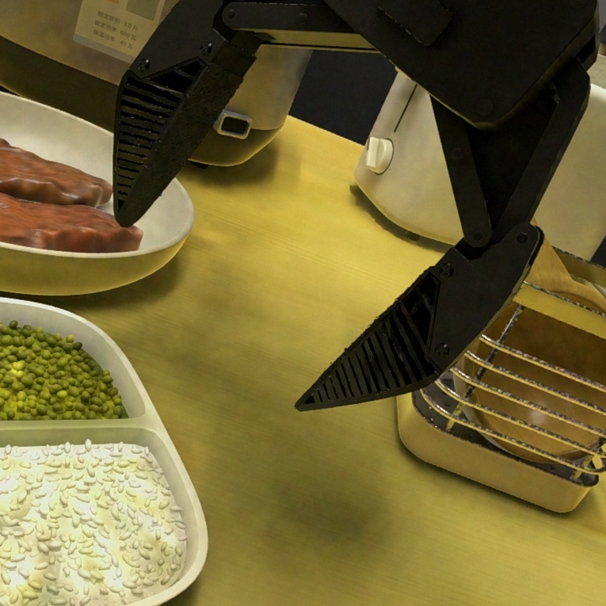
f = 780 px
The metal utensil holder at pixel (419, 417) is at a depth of 15 inches.
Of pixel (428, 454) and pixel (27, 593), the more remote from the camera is pixel (428, 454).
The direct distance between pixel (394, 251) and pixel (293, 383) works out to 10 inches.
